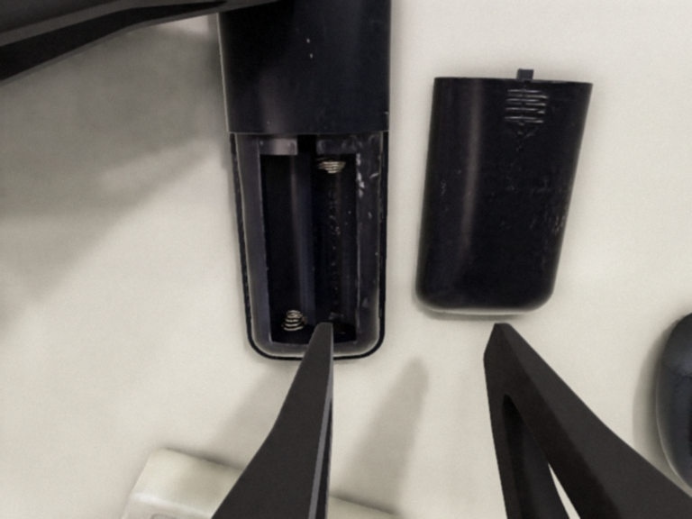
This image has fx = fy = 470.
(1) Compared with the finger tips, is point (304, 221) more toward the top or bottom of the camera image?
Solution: top
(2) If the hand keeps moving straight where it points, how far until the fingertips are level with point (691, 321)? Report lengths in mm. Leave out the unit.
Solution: 15
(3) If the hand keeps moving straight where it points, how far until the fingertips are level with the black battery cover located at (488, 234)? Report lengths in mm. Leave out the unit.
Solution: 20
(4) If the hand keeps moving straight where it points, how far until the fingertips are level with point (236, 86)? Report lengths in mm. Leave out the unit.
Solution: 33
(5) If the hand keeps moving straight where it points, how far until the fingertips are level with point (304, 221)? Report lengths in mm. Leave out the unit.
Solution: 27
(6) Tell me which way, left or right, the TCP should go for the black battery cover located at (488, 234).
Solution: right
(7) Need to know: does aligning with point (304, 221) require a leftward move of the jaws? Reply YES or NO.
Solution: YES
